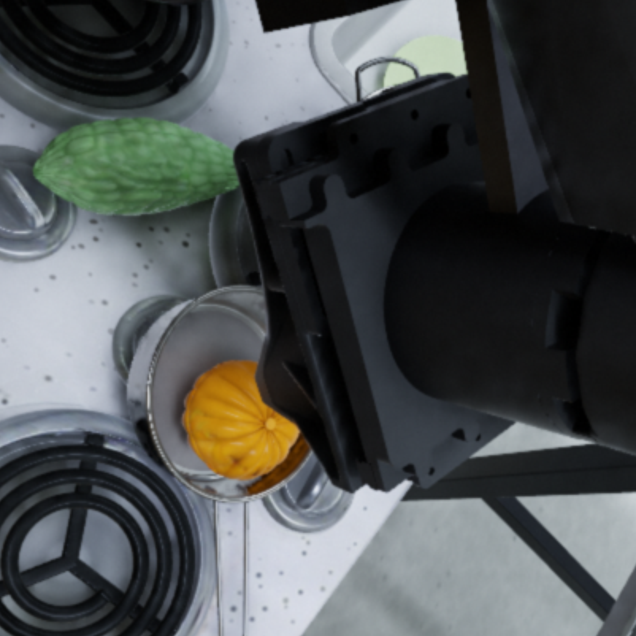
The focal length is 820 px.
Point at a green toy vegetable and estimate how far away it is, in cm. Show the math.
Location: (78, 175)
Edges: (136, 117), (136, 215)
Span in pixels = 215 − 117 = 98 px
Actual span ≈ 4.1 cm
Distance = focal length × actual span ÷ span in pixels = 820 × 4.1 ÷ 98 = 34.3 cm
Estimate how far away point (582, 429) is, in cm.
17.6
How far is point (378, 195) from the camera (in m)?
0.190
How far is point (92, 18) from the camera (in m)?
0.377
